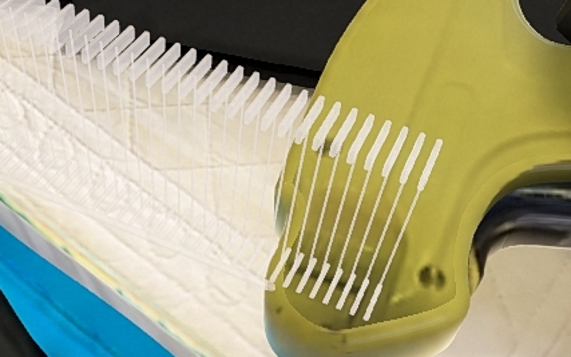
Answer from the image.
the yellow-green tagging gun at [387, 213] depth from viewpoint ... 15.2 centimeters
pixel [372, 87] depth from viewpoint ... 16.9 centimeters
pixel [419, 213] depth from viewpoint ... 15.2 centimeters
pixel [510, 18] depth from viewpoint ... 18.1 centimeters
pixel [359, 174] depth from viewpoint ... 15.7 centimeters
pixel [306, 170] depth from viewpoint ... 15.7 centimeters
